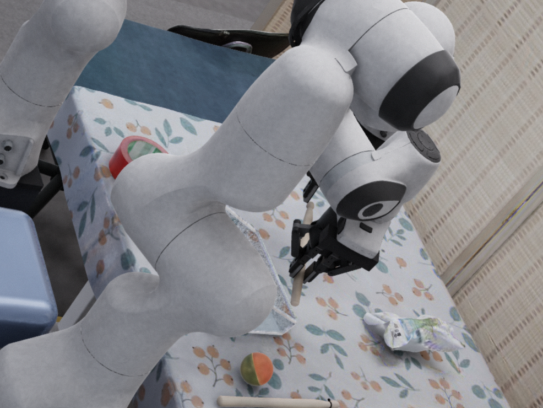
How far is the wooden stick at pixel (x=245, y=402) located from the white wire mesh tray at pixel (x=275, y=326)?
0.18 meters

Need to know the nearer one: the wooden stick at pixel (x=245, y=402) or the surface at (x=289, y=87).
the surface at (x=289, y=87)

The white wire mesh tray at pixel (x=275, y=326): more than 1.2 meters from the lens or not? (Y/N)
Y

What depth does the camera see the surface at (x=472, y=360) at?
2.31 meters

